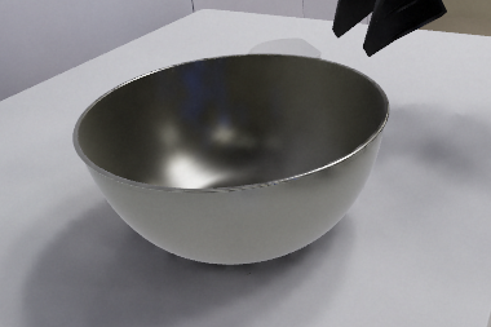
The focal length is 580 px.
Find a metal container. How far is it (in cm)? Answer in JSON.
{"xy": [288, 157], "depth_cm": 50.0}
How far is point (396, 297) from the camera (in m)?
0.365
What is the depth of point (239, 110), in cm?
50.8
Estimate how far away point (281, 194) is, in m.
0.323
